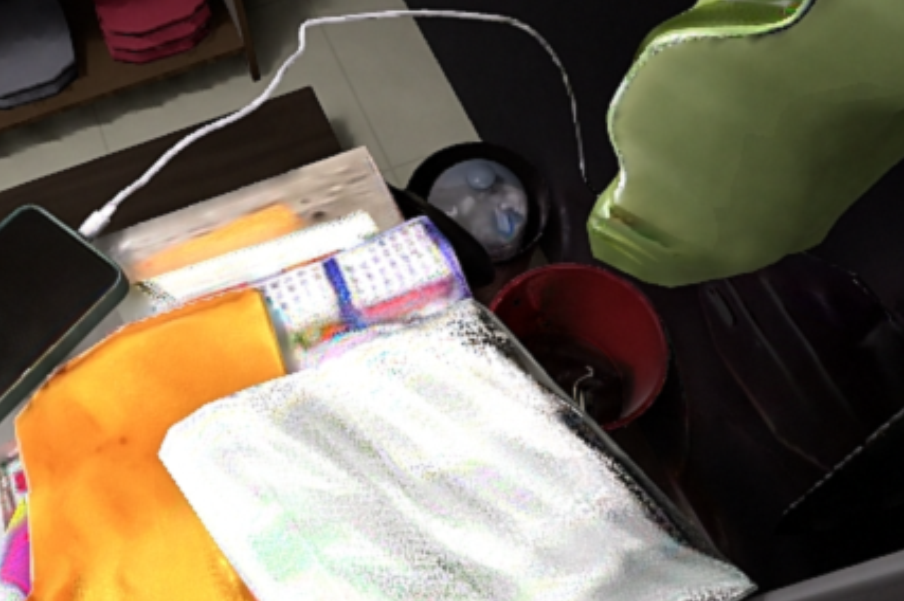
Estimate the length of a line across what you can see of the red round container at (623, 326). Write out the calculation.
True span ≈ 30.1 cm
Edges: (533, 269), (656, 396)
Span in the image = √((656 − 533)² + (396 − 269)²) = 177 px
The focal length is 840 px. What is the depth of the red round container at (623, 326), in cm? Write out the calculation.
Distance from the camera = focal length × true span ÷ span in the image = 840 × 30.1 ÷ 177 = 142.8 cm
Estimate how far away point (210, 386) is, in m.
0.381
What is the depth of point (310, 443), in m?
0.347
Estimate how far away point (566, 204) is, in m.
1.617
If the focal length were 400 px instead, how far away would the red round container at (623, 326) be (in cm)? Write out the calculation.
Distance from the camera = focal length × true span ÷ span in the image = 400 × 30.1 ÷ 177 = 68.0 cm
